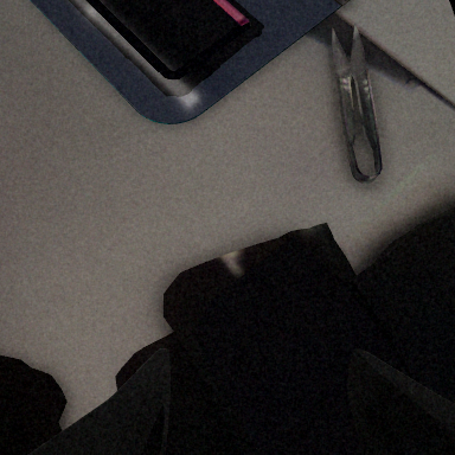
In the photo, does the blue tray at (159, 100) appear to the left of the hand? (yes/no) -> yes
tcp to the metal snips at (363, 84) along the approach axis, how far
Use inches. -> 7.1
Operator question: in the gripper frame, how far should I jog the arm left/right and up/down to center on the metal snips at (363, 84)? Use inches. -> 3.0 to the right, then 2.4 up
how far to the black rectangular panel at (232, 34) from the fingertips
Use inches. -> 9.0
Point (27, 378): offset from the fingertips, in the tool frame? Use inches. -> 4.2 to the left, then 2.8 down, then 2.9 forward
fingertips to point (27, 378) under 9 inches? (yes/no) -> yes
